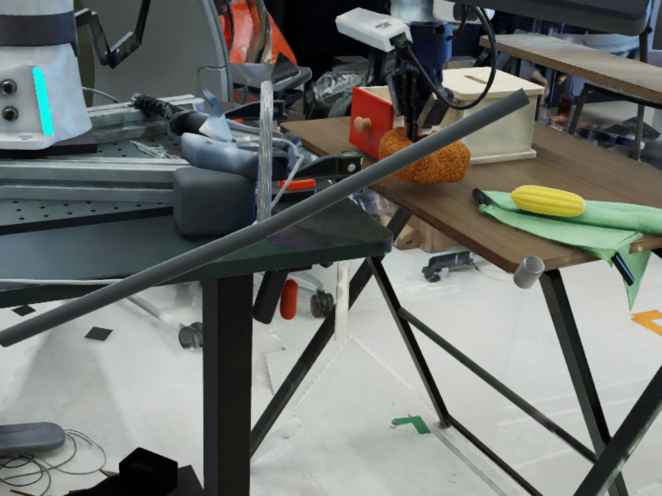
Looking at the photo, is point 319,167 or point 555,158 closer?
point 319,167

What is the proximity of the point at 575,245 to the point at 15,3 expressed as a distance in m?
0.69

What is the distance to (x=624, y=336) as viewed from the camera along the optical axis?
97.10 inches

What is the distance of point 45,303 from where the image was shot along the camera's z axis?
8.008 ft

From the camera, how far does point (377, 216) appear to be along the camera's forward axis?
315.1 centimetres

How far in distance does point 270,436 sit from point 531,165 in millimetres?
845

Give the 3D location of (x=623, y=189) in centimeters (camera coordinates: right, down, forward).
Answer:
(42.0, -8.5, 136.5)

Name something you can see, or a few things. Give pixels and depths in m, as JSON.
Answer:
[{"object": "white cable", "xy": [99, 282], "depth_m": 0.897}, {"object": "green cloth", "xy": [596, 226], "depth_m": 1.209}, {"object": "yellow toy corn", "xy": [577, 203], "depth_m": 1.200}]

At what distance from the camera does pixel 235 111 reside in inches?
53.21

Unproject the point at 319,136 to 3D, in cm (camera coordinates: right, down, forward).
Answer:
(-1.9, -18.0, 153.0)

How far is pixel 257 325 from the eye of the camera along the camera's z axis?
2.40 metres

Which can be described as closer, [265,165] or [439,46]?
[265,165]

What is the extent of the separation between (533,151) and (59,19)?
75.9 centimetres

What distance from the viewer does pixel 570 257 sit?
1.13 m

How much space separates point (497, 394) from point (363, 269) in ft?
1.81

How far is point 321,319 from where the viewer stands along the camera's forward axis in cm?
245.3

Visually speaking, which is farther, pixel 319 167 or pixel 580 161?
pixel 580 161

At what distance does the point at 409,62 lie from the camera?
1263 millimetres
